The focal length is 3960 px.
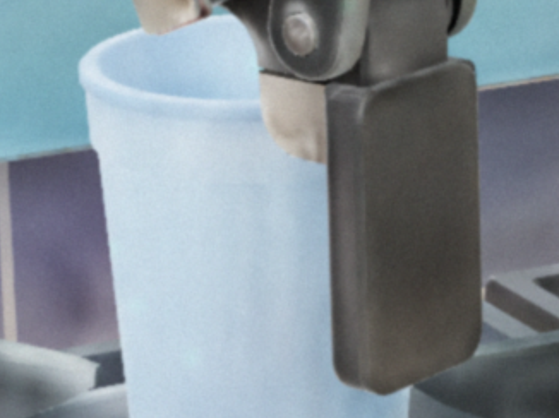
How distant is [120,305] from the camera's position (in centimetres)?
55.8

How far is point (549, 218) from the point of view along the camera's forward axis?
740 mm

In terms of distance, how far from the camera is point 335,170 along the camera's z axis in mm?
467

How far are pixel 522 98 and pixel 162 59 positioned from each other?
17.2 centimetres

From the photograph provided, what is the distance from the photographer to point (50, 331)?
2.303 feet

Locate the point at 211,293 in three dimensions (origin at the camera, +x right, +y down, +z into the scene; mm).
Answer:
(-9, 12, 542)

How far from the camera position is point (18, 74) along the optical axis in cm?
64.5

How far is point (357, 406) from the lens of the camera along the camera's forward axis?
55.2cm

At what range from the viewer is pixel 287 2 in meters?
0.463

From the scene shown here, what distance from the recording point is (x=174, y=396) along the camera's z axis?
0.552 meters

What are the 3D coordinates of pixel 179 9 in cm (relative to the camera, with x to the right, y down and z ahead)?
(-1.2, -2.4, 46.9)

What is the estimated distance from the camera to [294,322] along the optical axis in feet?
1.782

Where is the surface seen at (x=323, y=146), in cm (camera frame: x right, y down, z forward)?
(0.5, -0.7, 47.1)
